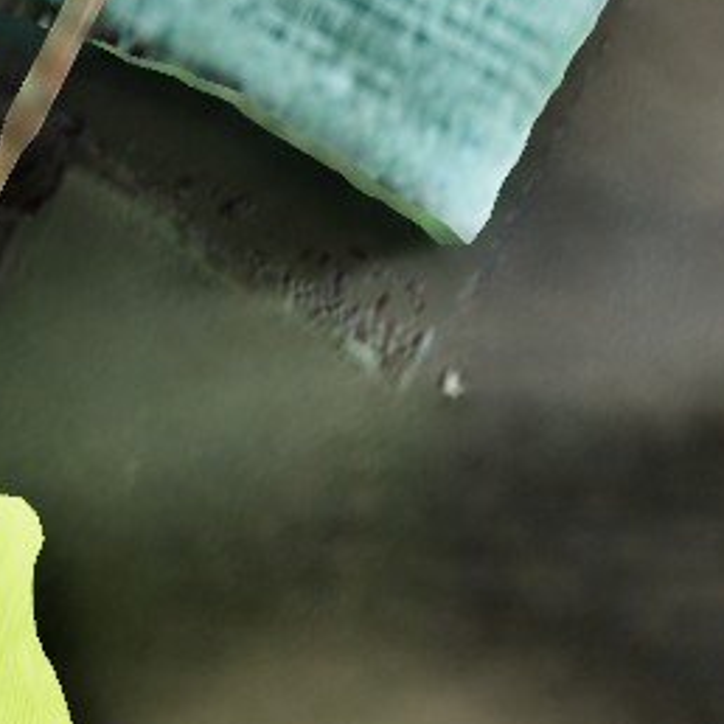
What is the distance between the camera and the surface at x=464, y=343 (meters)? About 0.155 meters
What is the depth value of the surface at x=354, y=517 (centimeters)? About 15.1 centimeters
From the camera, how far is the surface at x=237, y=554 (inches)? About 5.8 inches
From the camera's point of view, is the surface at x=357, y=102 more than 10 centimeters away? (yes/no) Yes
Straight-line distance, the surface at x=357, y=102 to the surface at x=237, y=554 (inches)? About 1.5 inches
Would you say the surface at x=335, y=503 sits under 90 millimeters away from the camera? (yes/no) No
